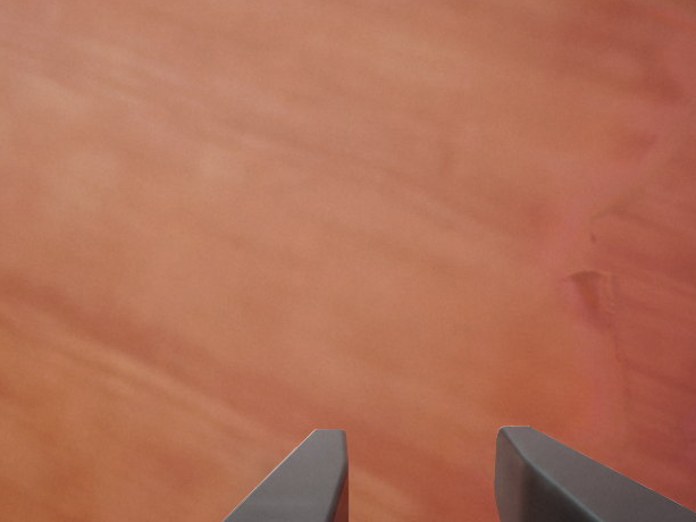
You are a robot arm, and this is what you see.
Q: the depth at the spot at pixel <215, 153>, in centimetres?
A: The depth is 21.9 cm.
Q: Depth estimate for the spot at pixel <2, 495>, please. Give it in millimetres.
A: I'd estimate 229 mm.
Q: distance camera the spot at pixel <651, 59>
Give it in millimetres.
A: Around 192 mm.
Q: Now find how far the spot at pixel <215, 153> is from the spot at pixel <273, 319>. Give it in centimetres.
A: Best guess: 4.9 cm.
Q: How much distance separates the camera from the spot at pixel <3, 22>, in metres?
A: About 0.240 m from the camera.
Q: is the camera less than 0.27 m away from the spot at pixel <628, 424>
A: yes
